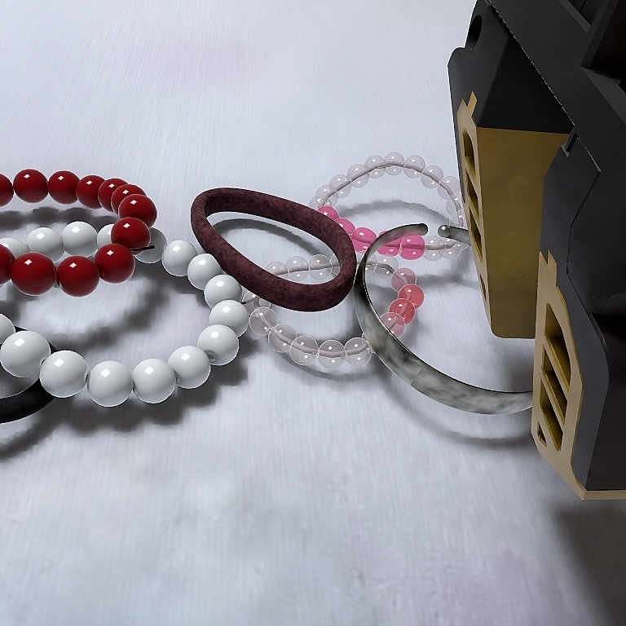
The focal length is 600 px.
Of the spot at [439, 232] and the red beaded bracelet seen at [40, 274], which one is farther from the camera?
the spot at [439, 232]
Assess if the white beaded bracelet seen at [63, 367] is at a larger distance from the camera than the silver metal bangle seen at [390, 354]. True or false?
false
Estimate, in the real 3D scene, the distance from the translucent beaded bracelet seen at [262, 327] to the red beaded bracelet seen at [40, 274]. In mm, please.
roughly 54mm
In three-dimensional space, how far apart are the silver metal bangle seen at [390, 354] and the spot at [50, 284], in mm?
roughly 82mm
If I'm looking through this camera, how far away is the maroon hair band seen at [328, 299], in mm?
roughly 157mm
